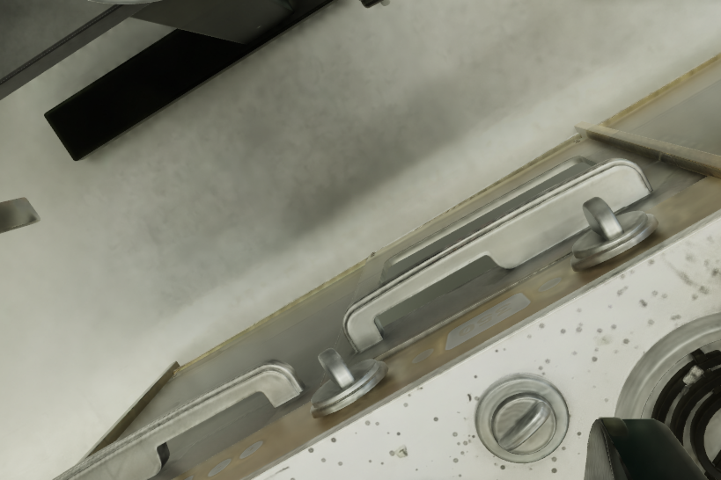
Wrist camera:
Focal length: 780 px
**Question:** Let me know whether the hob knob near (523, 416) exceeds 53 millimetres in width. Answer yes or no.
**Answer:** no

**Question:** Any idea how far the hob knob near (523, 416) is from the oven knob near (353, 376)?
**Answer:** Estimated: 110 millimetres.

